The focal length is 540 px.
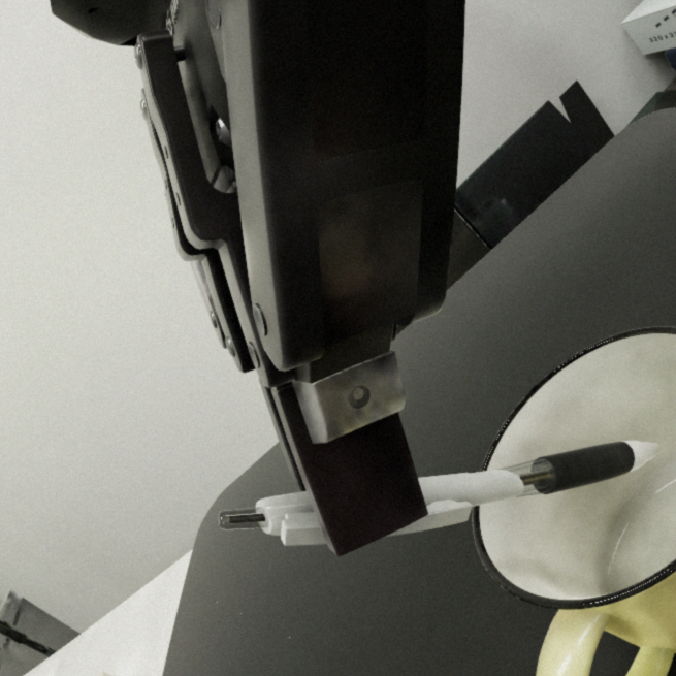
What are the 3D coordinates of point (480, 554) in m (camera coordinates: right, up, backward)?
(0.042, -0.067, -0.153)

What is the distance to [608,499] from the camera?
199mm

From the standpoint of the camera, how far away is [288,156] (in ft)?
0.182

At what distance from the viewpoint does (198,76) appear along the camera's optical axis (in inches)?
3.31

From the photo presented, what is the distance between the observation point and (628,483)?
0.199m

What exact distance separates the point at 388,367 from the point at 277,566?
0.385 m

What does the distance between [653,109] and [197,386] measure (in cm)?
133.4

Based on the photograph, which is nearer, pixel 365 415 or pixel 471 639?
pixel 365 415

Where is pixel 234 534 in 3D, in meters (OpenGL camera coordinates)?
(-0.110, -0.203, -0.532)

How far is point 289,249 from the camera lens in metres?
0.062

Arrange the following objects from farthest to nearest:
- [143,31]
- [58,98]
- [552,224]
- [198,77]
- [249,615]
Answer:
[58,98] > [552,224] > [249,615] > [143,31] > [198,77]

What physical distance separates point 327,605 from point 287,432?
286 millimetres

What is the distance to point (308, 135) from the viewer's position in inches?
2.17

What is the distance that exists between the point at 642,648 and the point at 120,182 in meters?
1.275

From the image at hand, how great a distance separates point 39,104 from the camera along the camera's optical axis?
3.526 feet

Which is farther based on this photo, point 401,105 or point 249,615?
point 249,615

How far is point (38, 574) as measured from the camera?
58.08 inches
